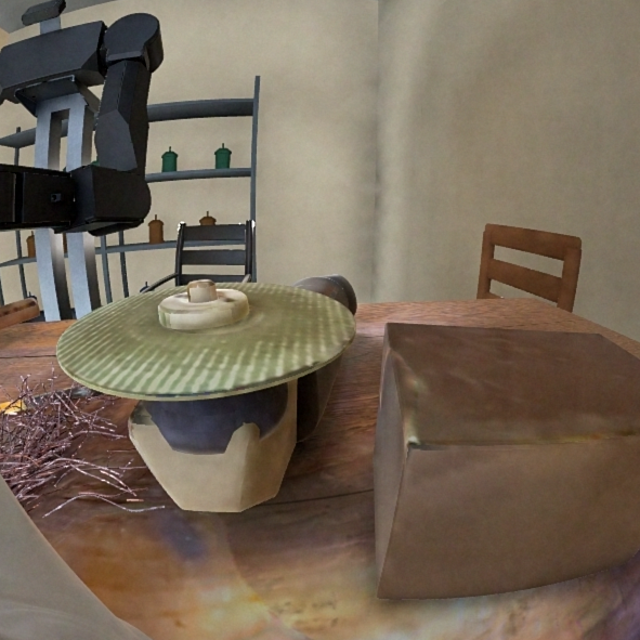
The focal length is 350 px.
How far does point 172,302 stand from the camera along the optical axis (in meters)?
0.10

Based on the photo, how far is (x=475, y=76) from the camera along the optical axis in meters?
1.24

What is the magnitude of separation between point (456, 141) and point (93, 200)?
167.5 centimetres

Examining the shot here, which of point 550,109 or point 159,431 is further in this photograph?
point 550,109

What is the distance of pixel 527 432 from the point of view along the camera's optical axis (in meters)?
0.07

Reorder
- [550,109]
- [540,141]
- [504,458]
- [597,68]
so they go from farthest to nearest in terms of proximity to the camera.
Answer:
1. [540,141]
2. [550,109]
3. [597,68]
4. [504,458]

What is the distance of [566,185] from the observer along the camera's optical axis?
0.89 m

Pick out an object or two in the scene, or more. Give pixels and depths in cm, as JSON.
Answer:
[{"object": "brown block", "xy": [468, 431], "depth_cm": 7.2}, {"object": "black chair", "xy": [238, 229], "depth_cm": 144.8}, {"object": "brown chair", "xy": [547, 240], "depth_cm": 66.8}]

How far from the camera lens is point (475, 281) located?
148.9 cm

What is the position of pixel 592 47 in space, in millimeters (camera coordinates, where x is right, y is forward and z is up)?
(854, 600, 880)

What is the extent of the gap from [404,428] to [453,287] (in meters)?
1.76

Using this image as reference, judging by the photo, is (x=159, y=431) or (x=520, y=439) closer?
(x=520, y=439)

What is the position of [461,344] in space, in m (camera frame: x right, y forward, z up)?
(0.053, 0.122, -0.009)

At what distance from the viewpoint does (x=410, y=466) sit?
71 millimetres

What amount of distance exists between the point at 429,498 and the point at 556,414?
0.04 meters

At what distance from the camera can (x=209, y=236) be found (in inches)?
58.22

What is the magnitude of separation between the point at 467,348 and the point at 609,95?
3.857ft

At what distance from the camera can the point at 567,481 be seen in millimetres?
66
